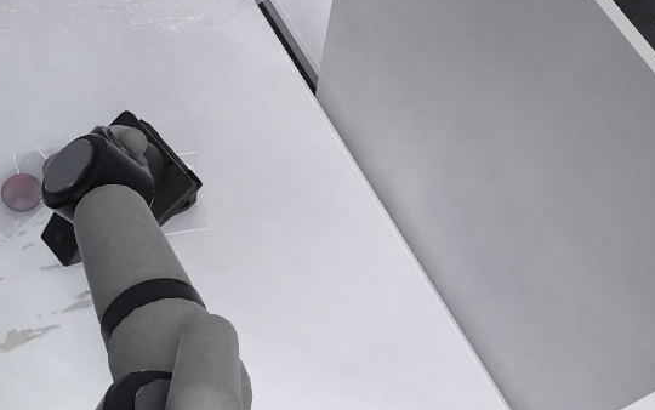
<question>Estimate, in the real 3D scene, the distance from point (x=570, y=211) to point (x=550, y=5). Tell me briefly.</question>
<answer>The distance is about 15.4cm.</answer>
<question>depth from camera for point (x=570, y=211)
Tell me briefly.</question>
<answer>Its depth is about 62.6cm.</answer>
<question>does point (x=550, y=5) sit closer to the lens than point (x=527, y=405) does</question>
<answer>yes</answer>
<question>How far into the scene is point (x=45, y=182), counting from the camera? Tell me briefly.</question>
<answer>That's 62.8cm.</answer>
